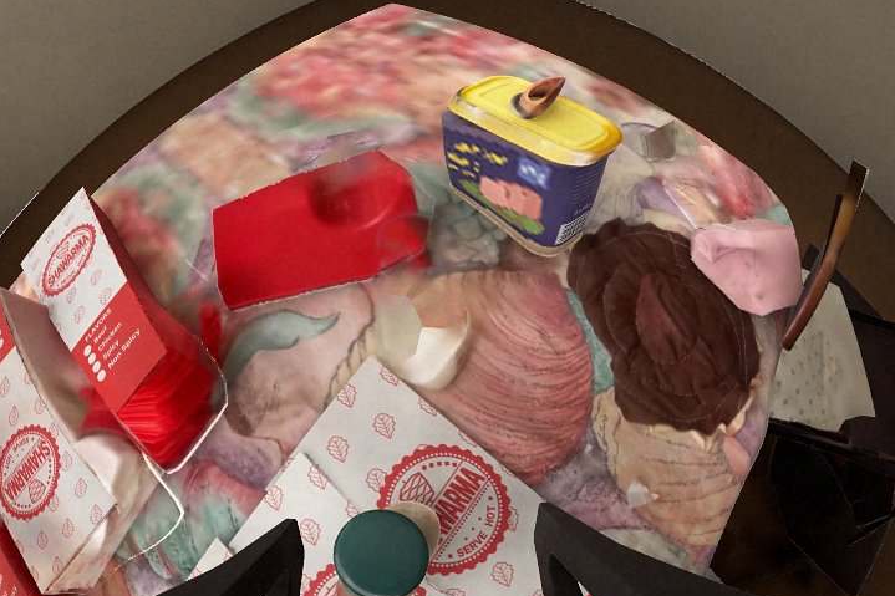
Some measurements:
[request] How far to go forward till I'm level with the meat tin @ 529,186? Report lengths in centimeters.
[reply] About 18.3 centimetres.
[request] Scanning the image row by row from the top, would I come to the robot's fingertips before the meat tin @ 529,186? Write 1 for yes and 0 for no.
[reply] 0.
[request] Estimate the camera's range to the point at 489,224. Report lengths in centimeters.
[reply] The point at 489,224 sits about 30.8 centimetres away.
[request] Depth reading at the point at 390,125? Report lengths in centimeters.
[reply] The camera is 35.8 centimetres from the point at 390,125.
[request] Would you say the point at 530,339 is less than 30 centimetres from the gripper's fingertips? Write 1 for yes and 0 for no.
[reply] 1
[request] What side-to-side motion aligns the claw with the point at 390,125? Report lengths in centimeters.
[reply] Close to 2.3 centimetres left.
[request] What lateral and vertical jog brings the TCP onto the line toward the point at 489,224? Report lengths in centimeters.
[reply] Shift 5.8 centimetres right and 7.5 centimetres up.
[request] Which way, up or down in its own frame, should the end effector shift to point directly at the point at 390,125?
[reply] In the tool frame, pointing straight at the point at 390,125 requires the gripper to move up.
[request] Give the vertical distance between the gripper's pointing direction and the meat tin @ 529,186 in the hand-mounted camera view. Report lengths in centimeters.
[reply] A correction of 10.2 centimetres up.
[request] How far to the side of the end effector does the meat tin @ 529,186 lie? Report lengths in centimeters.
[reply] 7.4 centimetres right or so.
